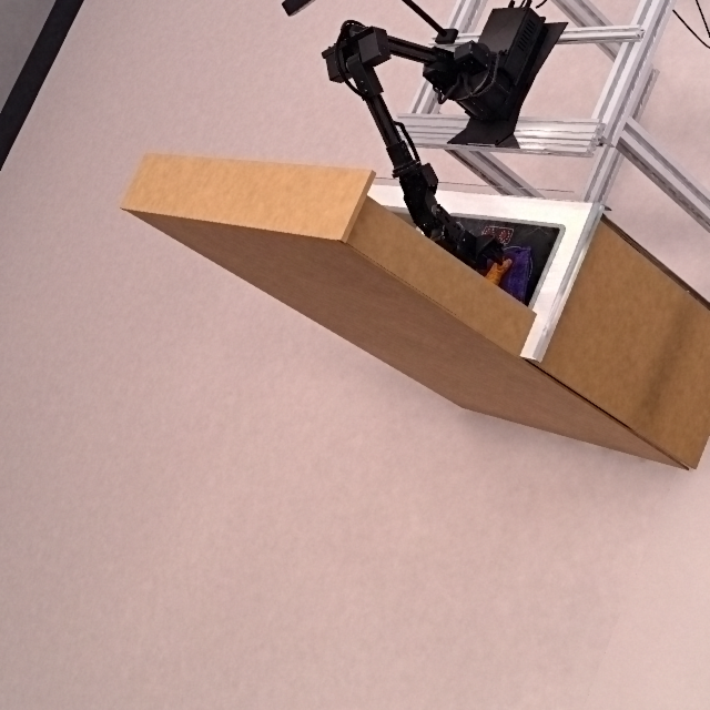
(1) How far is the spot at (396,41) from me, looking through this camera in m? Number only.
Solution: 1.99
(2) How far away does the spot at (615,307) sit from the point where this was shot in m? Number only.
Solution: 2.11
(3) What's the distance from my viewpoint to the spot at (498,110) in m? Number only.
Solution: 2.15
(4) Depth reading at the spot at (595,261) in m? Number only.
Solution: 2.06
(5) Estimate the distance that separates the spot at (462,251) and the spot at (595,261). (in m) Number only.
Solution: 0.24
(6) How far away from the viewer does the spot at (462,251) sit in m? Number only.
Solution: 1.98
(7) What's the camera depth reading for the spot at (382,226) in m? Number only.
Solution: 1.79
